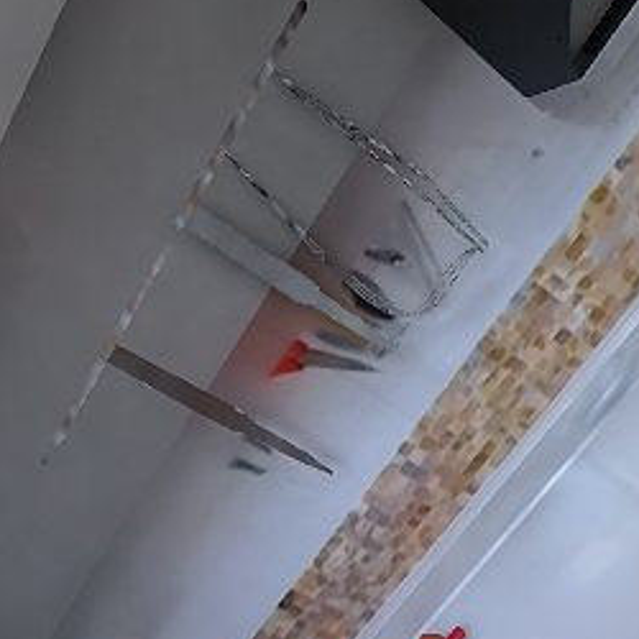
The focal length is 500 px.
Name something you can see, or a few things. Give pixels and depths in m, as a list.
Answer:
- hanging utensil (292, 282): 0.531 m

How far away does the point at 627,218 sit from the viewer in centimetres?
66.5

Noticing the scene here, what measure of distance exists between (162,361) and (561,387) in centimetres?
50.6

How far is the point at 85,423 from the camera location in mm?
523

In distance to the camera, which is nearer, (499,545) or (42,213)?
(42,213)

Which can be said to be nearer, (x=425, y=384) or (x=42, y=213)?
(x=42, y=213)

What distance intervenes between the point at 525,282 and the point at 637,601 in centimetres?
36.0

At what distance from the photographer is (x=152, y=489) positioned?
0.560 m

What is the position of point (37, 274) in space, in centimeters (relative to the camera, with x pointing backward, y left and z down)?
(-48.4, 29.8, -4.2)

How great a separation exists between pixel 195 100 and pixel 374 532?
0.562 metres

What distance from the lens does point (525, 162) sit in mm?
615

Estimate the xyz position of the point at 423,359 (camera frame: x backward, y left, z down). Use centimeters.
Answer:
(-62.8, -11.5, 5.8)

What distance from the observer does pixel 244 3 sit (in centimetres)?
50.4

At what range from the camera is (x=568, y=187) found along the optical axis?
2.087 ft

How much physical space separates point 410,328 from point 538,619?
377mm

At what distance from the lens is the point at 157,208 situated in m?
0.509

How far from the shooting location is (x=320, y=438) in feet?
2.003
